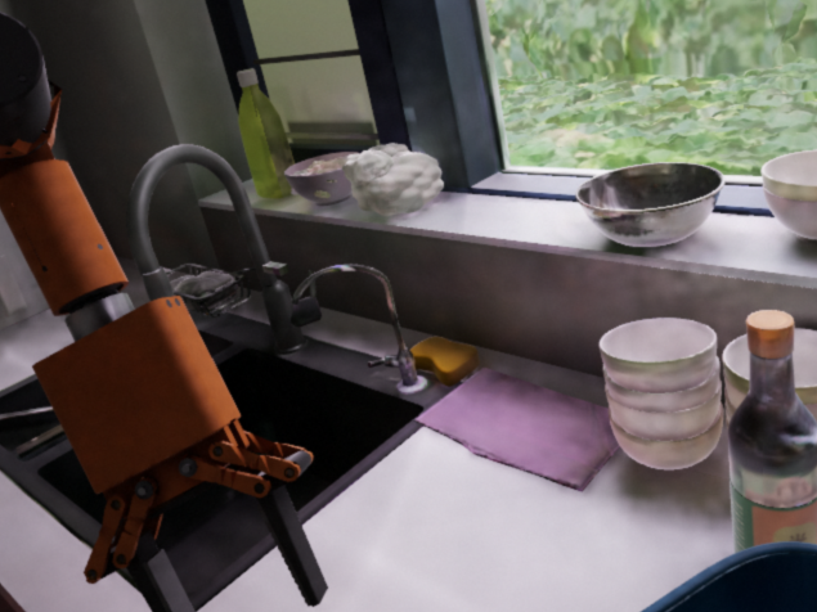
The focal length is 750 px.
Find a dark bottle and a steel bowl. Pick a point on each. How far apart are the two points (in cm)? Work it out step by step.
Dark bottle: pixel (773, 454), depth ≈ 55.0 cm
Steel bowl: pixel (637, 201), depth ≈ 94.8 cm
Difference across the image ≈ 21.2 cm
Depth difference = 94.8 - 55.0 = 39.8 cm
Total distance = √(difference across the image² + depth difference²) = √(21.2² + 39.8²) = 45.1 cm
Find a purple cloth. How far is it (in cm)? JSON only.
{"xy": [520, 422], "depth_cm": 88.6}
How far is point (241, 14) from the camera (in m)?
1.387
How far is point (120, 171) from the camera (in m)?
1.631
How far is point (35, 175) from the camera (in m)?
0.422
